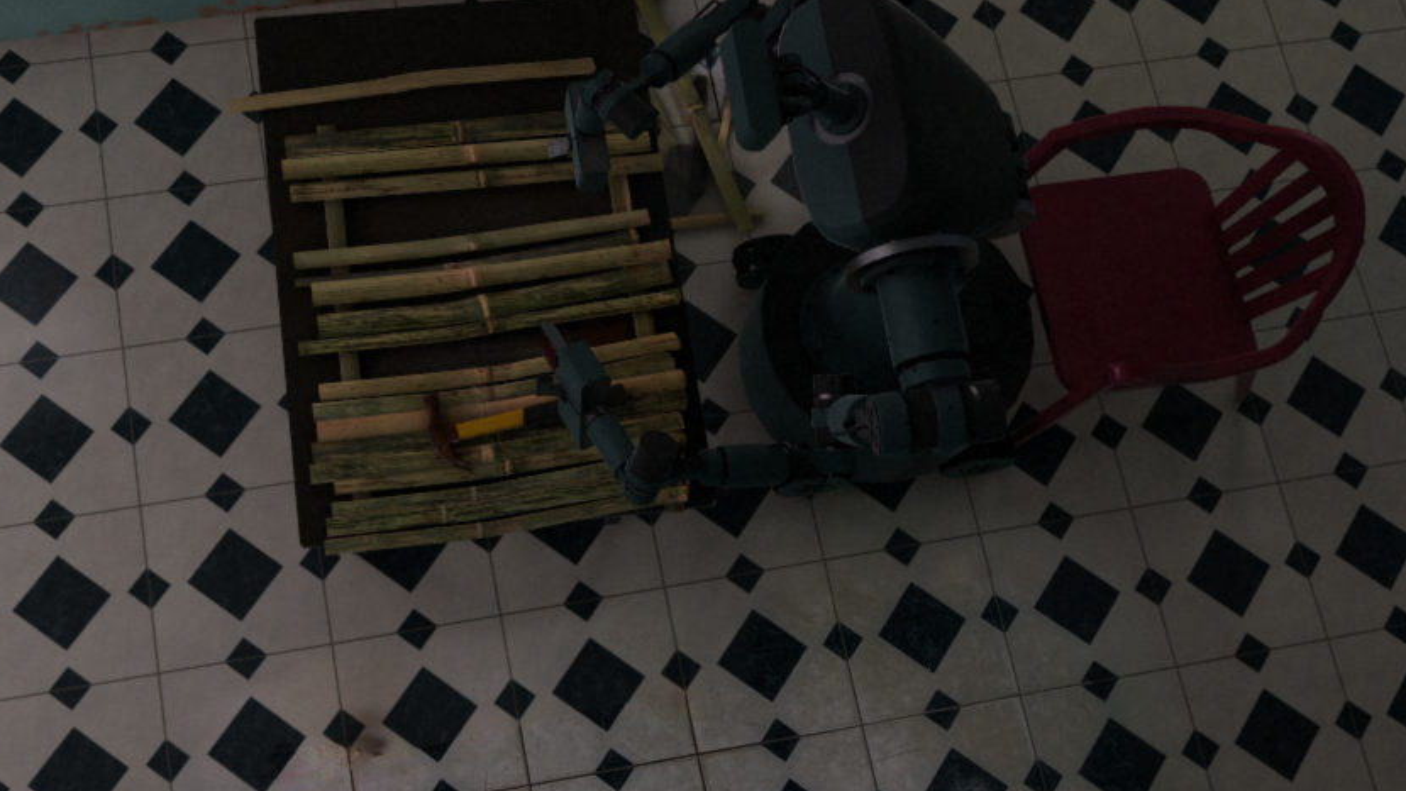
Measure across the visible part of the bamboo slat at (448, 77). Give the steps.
True span ≈ 60.4 cm
Edges: (227, 102), (592, 62)
Span in the image = sqrt((592 - 227)^2 + (102 - 62)^2) = 367 px
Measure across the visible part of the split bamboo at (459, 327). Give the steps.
True span ≈ 55.6 cm
Edges: (298, 342), (651, 311)
Span in the image = sqrt((651 - 298)^2 + (342 - 311)^2) = 354 px
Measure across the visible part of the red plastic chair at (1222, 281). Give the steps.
True span ≈ 51.3 cm
Edges: (1030, 272), (1341, 288)
Span in the image = sqrt((1341 - 1030)^2 + (288 - 272)^2) = 311 px
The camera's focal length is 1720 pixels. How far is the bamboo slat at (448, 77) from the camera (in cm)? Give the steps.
Depth = focal length * true span / span in the image = 1720 * 60.4 / 367 = 283.1 cm
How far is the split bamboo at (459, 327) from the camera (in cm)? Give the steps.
Depth = focal length * true span / span in the image = 1720 * 55.6 / 354 = 270.1 cm
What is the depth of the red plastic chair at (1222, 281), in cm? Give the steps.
Depth = focal length * true span / span in the image = 1720 * 51.3 / 311 = 283.7 cm
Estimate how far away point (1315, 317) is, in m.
2.838
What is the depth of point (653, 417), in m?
2.657
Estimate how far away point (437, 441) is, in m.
2.589
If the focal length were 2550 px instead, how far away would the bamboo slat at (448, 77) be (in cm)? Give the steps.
Depth = focal length * true span / span in the image = 2550 * 60.4 / 367 = 419.7 cm
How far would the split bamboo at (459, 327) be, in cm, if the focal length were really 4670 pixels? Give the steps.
Depth = focal length * true span / span in the image = 4670 * 55.6 / 354 = 733.5 cm
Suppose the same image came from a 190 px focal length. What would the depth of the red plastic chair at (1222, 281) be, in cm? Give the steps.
Depth = focal length * true span / span in the image = 190 * 51.3 / 311 = 31.3 cm
